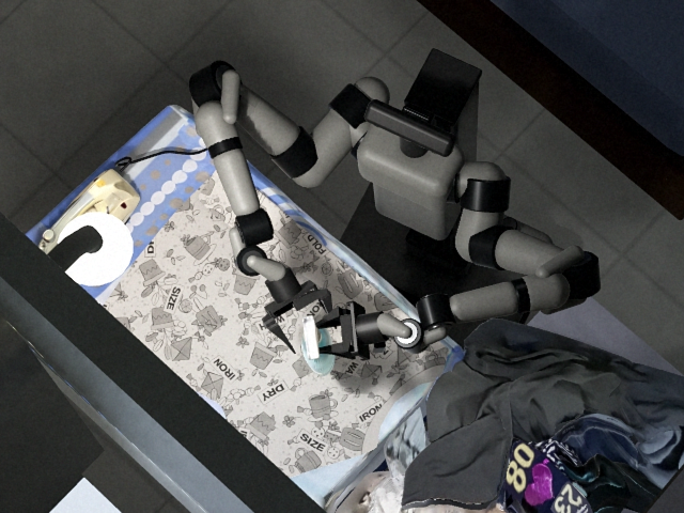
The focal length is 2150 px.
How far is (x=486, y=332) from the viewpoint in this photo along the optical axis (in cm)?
437.2

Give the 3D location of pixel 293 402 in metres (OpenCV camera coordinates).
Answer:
(-0.096, 0.287, 4.234)

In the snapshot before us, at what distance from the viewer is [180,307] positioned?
430.2 centimetres

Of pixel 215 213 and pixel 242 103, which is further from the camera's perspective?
pixel 215 213

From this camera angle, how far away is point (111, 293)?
431.8 cm

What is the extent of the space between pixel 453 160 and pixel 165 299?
656 millimetres

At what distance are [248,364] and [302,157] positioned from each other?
432 mm

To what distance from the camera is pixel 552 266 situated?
3.952 metres

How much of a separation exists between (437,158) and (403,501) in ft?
2.228

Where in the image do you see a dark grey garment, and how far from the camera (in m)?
[483,405], 4.247 m

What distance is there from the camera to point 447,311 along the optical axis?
391.6 cm

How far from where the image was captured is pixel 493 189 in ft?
13.530

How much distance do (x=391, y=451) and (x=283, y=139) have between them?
65.8cm

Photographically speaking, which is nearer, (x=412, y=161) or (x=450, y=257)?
(x=412, y=161)

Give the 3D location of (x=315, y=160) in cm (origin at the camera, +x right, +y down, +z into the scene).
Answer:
(-5.1, -18.6, 417.5)

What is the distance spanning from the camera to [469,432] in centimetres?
422.0

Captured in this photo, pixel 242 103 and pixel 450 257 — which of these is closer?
pixel 242 103

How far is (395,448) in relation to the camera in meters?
4.263
